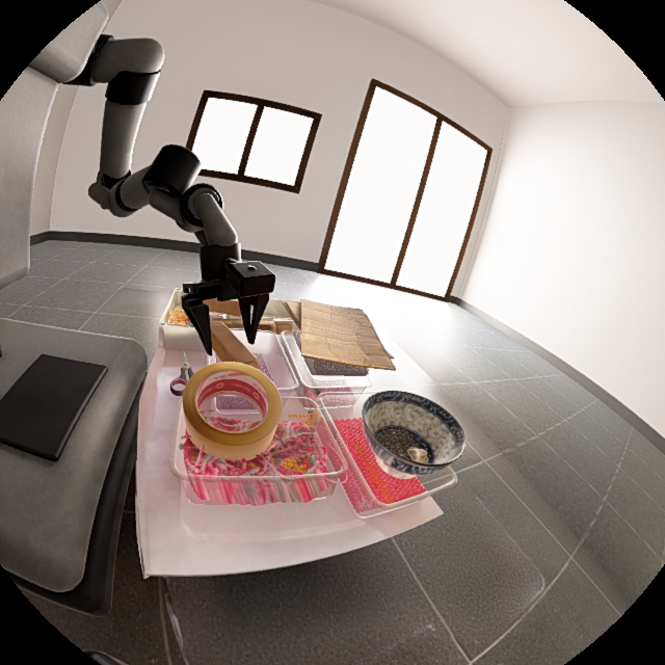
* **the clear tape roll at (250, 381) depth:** 298 millimeters.
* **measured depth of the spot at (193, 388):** 254 millimeters.
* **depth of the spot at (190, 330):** 449 millimeters.
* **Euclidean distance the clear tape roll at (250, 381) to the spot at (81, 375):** 285 millimeters.
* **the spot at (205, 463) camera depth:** 229 millimeters.
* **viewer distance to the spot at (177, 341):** 448 millimeters.
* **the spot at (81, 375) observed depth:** 295 millimeters.
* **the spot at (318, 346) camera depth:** 350 millimeters.
